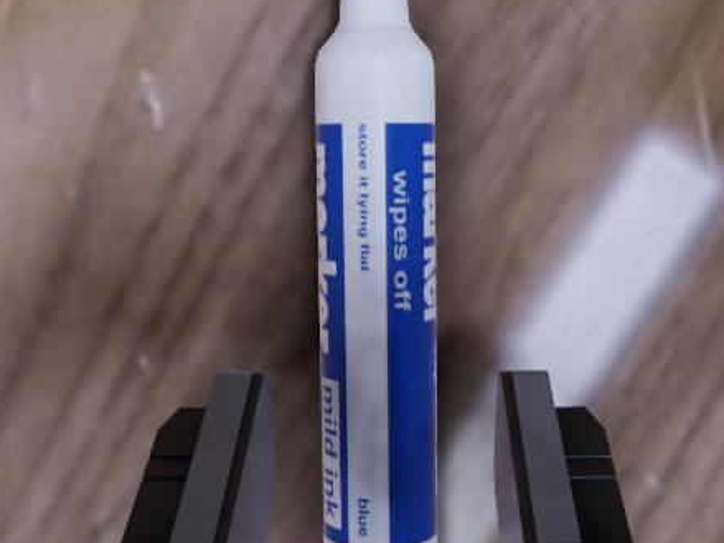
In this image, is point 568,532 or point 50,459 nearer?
point 568,532

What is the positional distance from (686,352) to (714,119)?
0.125ft

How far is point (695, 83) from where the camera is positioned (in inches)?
7.33

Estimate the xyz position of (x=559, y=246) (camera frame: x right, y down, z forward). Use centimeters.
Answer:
(3.2, -0.4, 19.0)

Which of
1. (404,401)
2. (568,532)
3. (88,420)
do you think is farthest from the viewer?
(88,420)

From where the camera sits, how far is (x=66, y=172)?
7.54 inches

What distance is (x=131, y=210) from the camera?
192mm

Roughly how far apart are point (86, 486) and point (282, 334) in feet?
0.14

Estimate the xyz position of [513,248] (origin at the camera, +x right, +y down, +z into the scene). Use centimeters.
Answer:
(2.5, -0.4, 19.0)

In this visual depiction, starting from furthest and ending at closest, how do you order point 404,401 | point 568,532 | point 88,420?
point 88,420
point 404,401
point 568,532

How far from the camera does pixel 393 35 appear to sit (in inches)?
6.76

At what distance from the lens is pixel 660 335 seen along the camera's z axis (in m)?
0.19

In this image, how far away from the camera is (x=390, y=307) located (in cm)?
17.4

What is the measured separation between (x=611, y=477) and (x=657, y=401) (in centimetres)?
4.8

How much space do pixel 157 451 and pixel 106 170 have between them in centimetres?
5.6

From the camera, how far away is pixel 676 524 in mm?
194

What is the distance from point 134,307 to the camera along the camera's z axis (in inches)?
7.62

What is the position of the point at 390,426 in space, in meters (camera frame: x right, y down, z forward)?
(0.004, 0.023, 0.176)

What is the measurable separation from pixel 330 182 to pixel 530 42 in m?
0.04

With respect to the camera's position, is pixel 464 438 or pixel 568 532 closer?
pixel 568 532

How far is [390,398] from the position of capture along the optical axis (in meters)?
0.17
